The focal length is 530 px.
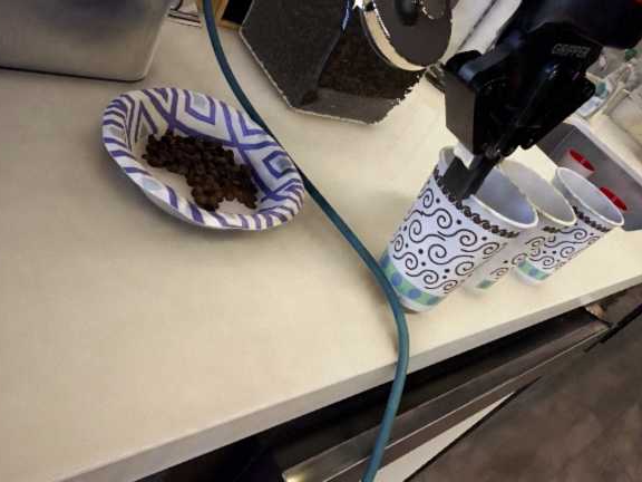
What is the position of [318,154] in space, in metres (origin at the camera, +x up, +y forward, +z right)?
(0.090, 0.560, -0.002)

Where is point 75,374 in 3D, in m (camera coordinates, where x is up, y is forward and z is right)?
(-0.066, 0.272, -0.121)

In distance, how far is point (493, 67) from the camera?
268 millimetres

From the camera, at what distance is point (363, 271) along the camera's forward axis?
451 millimetres

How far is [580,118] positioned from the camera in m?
1.521

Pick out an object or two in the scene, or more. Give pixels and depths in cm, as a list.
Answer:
- paper cup (451, 246): 37.9 cm
- blue cable (394, 396): 38.3 cm

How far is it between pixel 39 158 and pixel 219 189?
0.121 metres

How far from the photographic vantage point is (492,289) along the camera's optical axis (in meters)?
0.538

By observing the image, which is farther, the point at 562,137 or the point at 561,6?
the point at 562,137

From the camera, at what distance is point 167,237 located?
370 mm

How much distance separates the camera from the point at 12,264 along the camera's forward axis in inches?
11.78

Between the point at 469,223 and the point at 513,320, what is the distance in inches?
7.93

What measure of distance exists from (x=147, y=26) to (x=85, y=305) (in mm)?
254

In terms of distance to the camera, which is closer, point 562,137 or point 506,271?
point 506,271

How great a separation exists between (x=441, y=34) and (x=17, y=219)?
17.82 inches

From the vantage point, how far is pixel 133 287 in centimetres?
32.6

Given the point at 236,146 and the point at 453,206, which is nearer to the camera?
the point at 453,206

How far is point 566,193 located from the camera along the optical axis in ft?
1.730
